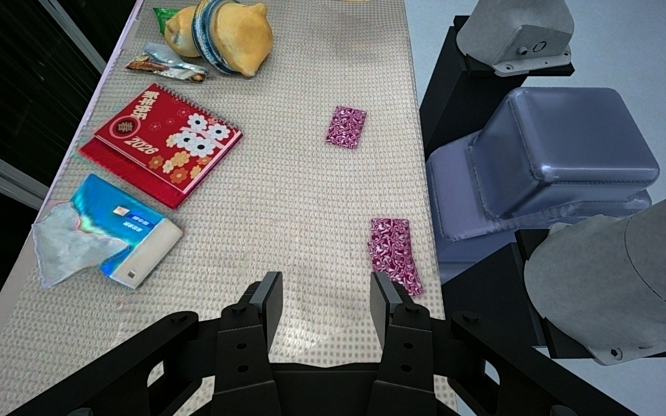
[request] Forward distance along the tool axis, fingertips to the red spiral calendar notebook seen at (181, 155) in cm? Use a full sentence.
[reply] Only counting the approach direction, the red spiral calendar notebook seen at (181, 155) is forward of the fingertip plane by 36.4 centimeters.
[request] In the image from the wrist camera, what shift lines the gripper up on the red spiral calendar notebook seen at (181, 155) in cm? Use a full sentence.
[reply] In the plane perpendicular to the gripper's axis, the tool must move to align with the red spiral calendar notebook seen at (181, 155) by 23.6 centimeters left and 7.2 centimeters up.
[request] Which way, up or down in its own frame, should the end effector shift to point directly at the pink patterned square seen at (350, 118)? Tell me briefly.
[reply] Move the gripper up.
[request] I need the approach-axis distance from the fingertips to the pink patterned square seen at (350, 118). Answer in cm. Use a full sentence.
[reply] In the gripper's forward direction, the gap from the tips to the pink patterned square seen at (350, 118) measures 42.2 centimeters.
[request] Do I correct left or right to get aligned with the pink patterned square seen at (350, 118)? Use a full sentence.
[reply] With the gripper as reference, the pink patterned square seen at (350, 118) sits to the right.
